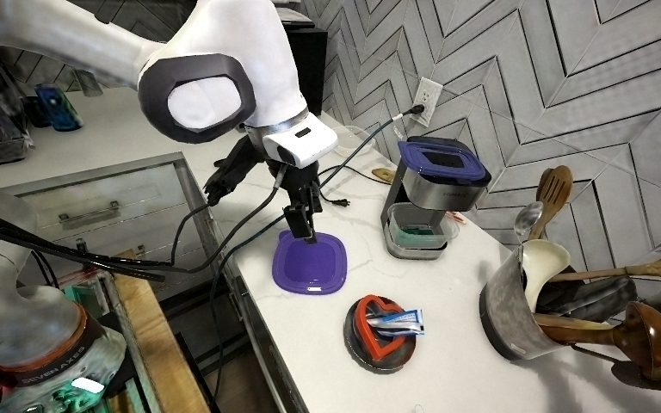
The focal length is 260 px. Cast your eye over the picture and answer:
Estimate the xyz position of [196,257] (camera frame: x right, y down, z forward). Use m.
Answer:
(-0.636, 0.243, 1.254)

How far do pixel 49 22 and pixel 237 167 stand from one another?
22.5 cm

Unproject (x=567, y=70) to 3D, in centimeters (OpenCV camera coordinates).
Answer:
(45.8, -26.4, 51.1)

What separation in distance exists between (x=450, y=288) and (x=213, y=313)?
2.018 feet

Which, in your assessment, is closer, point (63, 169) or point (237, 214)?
point (237, 214)

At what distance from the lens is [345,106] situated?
1.10 metres

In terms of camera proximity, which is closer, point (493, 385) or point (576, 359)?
point (493, 385)

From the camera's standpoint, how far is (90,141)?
2.875 feet

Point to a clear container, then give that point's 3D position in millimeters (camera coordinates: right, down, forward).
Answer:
(446, 227), at (276, 50, 629)

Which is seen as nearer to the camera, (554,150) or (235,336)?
(554,150)

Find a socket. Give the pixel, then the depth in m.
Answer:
(434,91), 0.746 m

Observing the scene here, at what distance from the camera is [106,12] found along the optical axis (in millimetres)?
1037

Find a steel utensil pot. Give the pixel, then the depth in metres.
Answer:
(503, 288), 0.500 metres

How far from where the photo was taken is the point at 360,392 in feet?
1.45

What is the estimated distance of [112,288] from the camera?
67.9 cm

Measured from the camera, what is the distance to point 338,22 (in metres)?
0.98

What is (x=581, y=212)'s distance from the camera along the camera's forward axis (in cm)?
56.4

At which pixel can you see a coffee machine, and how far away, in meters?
[426,196], 0.513 meters

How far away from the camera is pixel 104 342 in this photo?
0.52 m

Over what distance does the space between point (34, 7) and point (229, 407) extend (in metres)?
1.38

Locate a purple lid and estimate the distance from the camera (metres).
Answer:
(302, 264), 0.610 metres

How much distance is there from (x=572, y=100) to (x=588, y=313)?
397 mm

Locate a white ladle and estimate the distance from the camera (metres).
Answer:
[539,269], 0.481 metres
